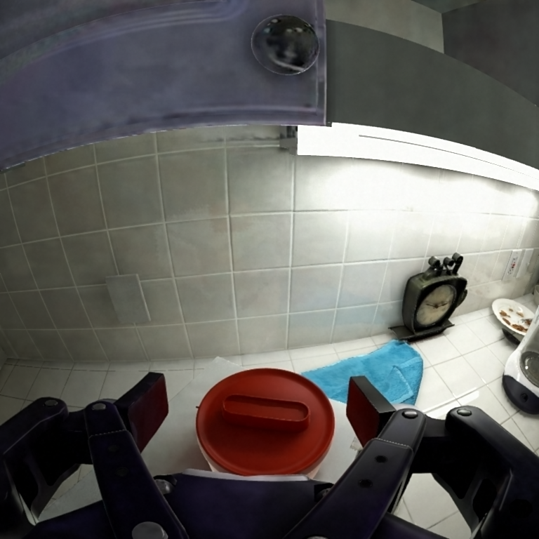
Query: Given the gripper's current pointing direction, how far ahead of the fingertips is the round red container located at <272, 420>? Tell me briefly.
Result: 6.9 centimetres or so.
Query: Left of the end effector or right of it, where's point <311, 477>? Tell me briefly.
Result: Going by the photo, right.
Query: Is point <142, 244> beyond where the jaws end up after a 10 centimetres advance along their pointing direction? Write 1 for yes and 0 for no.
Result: 1
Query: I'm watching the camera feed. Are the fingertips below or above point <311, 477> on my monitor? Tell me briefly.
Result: The fingertips appear above point <311, 477> in the shot.
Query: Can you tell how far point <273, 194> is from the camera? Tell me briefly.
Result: Estimated at 45.3 centimetres.
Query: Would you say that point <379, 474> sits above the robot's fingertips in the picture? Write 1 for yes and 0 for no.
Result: 0.
